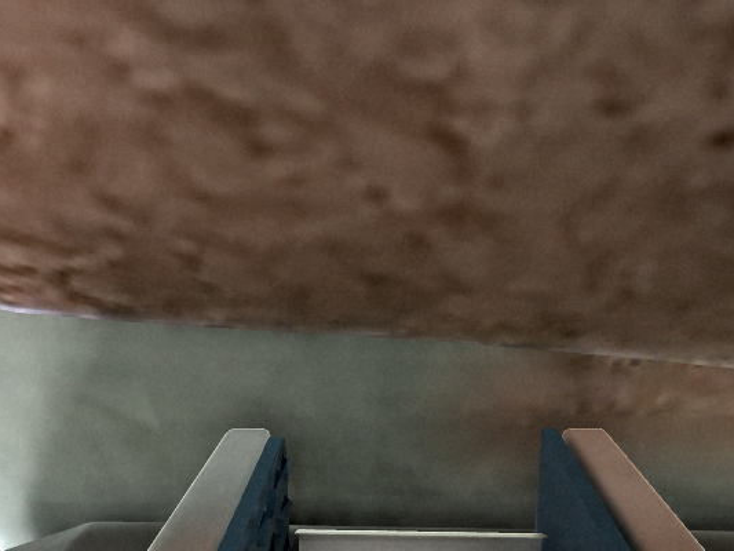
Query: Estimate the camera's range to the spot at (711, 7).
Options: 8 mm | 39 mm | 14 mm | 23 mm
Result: 39 mm
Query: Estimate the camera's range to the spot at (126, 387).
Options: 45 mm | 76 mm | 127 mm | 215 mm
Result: 76 mm
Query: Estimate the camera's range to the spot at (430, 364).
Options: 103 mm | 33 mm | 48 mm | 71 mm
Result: 71 mm
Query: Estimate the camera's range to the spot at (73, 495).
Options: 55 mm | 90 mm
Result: 90 mm
